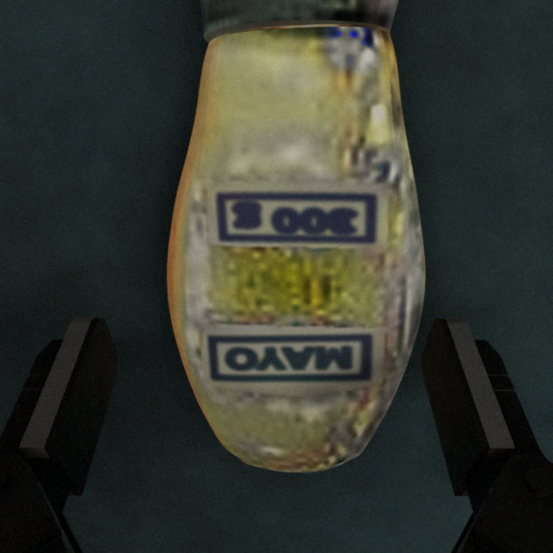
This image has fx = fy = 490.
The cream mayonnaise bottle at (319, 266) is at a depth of 0.124 m.
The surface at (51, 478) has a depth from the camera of 0.100 m.
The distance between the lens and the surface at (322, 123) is 0.110 m.
